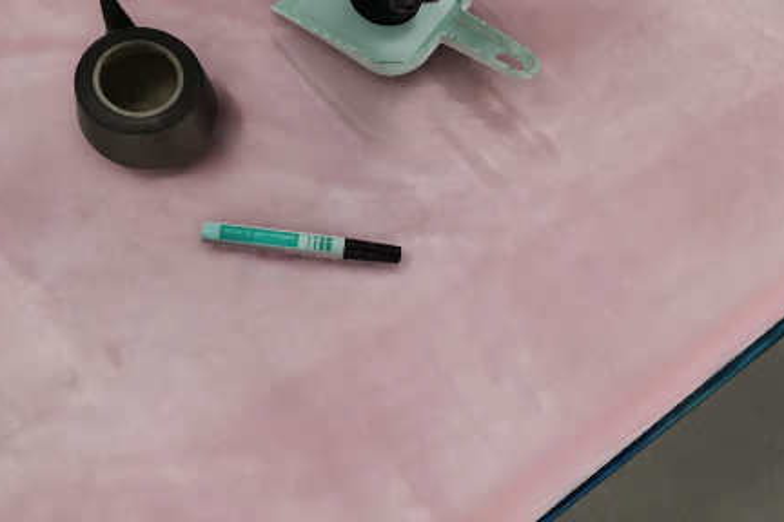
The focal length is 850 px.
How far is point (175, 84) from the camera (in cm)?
64.8
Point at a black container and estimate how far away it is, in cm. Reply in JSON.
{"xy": [142, 120], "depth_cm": 58.3}
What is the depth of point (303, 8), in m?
0.69
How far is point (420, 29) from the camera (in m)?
0.71
